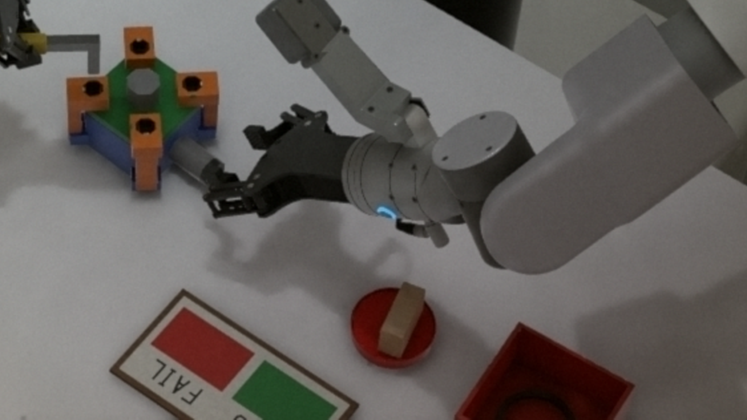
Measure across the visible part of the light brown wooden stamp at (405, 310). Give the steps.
Physical size ≈ 5.2 cm
Opposite edges: (386, 353), (417, 285)
Apparent size = sqrt((417 - 386)^2 + (353 - 285)^2) = 75 px
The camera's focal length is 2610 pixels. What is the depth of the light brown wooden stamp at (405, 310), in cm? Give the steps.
Distance = focal length * physical size / apparent size = 2610 * 5.2 / 75 = 181.0 cm
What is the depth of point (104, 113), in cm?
192.9
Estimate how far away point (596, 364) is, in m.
1.808
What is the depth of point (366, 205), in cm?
176.3
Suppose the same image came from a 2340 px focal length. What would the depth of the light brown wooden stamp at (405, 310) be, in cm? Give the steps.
Distance = focal length * physical size / apparent size = 2340 * 5.2 / 75 = 162.2 cm
